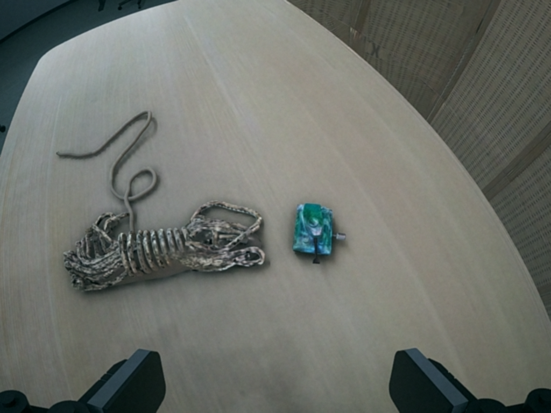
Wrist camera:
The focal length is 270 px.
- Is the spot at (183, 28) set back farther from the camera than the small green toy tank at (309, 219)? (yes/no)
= yes
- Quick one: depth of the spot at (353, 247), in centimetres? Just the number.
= 26.0
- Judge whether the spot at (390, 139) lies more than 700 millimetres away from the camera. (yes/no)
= no
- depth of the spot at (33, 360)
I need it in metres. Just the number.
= 0.175
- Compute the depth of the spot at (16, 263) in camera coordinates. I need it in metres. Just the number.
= 0.224
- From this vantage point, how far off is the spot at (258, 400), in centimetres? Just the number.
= 18.8
